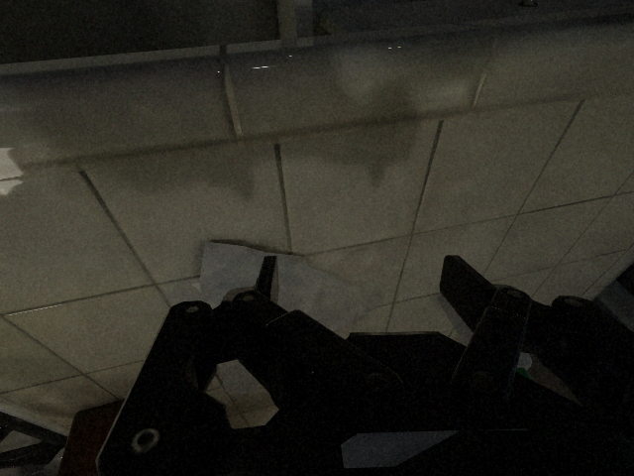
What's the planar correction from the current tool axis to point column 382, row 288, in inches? 2.1 inches to the right, 3.6 inches down.
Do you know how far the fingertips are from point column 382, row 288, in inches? 6.6 inches.
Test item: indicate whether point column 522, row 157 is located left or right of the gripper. Right.
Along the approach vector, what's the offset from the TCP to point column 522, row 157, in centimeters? 9.0 centimeters.
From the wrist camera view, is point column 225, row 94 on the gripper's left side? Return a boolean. True
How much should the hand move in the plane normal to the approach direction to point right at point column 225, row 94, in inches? 2.7 inches to the left, 3.5 inches up.
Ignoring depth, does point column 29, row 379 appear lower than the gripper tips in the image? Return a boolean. True.
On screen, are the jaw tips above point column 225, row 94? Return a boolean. False.
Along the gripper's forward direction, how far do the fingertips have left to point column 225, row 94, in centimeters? 2.4 centimeters.
